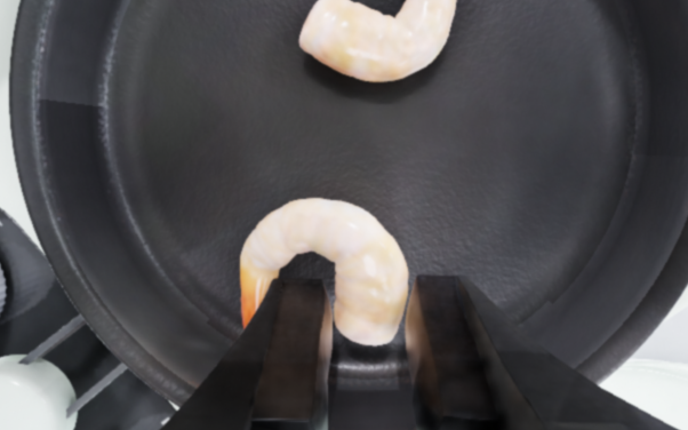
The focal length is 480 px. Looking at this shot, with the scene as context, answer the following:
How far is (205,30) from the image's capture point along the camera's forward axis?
135mm

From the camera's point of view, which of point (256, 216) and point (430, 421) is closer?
point (430, 421)

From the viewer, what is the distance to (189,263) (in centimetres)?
14.5

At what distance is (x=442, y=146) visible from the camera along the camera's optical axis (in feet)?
0.442

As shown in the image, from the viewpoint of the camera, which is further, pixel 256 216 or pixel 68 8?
pixel 256 216

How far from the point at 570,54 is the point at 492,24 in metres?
0.022

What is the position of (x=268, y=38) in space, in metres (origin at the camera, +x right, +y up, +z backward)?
(-0.021, 0.049, -0.134)

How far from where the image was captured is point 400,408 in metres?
0.130

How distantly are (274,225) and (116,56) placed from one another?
2.76 inches

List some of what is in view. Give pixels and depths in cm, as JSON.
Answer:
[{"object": "shrimp", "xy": [296, 228], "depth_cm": 11.0}]

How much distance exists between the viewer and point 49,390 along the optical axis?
0.377 ft

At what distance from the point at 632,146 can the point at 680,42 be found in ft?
0.092

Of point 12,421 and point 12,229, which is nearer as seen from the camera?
point 12,421

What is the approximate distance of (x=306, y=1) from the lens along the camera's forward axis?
13.2 centimetres

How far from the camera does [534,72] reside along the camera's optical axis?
13.0 cm

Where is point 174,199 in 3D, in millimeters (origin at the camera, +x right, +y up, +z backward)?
(-50, 5, -142)

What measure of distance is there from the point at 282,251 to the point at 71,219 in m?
0.055

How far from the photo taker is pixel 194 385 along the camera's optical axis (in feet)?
0.403
